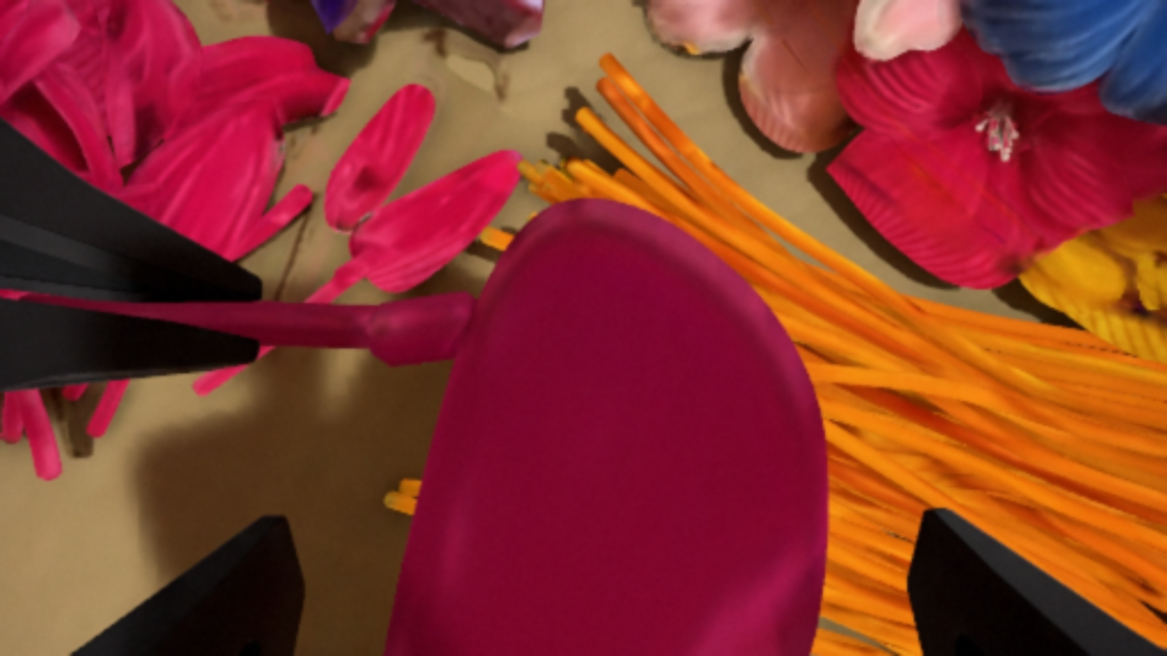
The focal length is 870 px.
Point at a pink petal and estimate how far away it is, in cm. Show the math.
Position in the image: (411, 219)
Opposite edges: (397, 198), (434, 273)
Size in pixels = sqrt((434 - 397)^2 + (273 - 198)^2) = 84 px
Real size: about 3.1 cm
Distance from the camera = focal length * real size / size in pixels = 870 * 3.1 / 84 = 32.1 cm
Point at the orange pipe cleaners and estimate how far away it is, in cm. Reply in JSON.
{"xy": [582, 115], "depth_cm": 28.9}
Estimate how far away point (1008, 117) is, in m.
0.304
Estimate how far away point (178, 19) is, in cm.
30.3
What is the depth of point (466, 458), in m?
0.116
